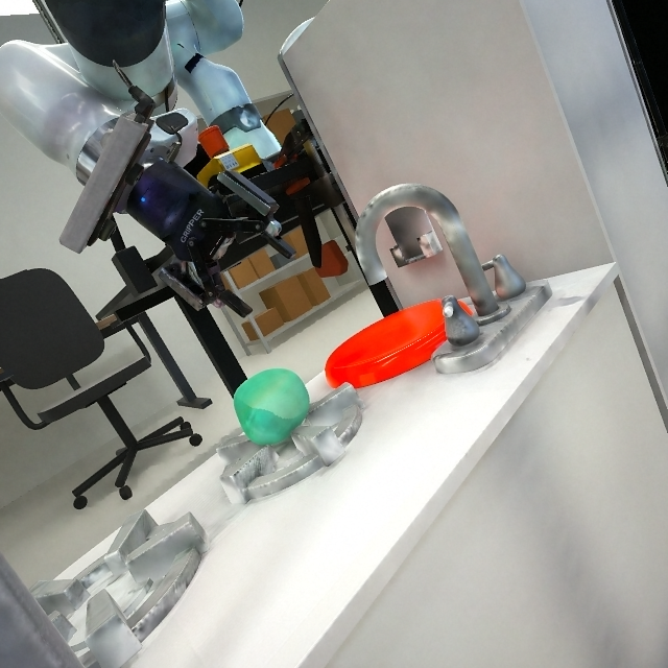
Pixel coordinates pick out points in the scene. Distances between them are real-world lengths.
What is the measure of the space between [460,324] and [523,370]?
0.070 m

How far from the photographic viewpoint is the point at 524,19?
0.403 m

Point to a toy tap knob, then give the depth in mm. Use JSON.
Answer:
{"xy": [508, 287], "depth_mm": 440}

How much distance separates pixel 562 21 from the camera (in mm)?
457

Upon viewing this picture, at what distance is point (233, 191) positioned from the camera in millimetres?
453

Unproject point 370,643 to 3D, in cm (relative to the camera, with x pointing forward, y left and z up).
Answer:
(22.1, -1.7, -15.0)

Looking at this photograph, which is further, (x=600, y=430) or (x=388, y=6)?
(x=388, y=6)

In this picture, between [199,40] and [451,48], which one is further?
[199,40]

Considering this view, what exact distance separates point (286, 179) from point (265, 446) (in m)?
0.440

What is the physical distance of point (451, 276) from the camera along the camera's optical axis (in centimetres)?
58.7

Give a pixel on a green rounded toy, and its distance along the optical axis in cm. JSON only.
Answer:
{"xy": [275, 414], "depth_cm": 36.4}

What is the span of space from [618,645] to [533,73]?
49.3cm

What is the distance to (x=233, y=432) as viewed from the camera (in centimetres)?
208.5

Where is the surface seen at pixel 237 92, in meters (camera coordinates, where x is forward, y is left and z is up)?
(0.963, 0.203, 0.508)

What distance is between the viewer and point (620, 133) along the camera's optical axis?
51.5cm

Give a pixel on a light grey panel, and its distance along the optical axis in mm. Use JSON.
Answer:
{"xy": [297, 29], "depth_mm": 624}

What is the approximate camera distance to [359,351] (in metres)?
0.509

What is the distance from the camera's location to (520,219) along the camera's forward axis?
492mm

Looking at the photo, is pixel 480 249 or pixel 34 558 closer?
pixel 480 249

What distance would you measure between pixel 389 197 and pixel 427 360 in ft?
0.507
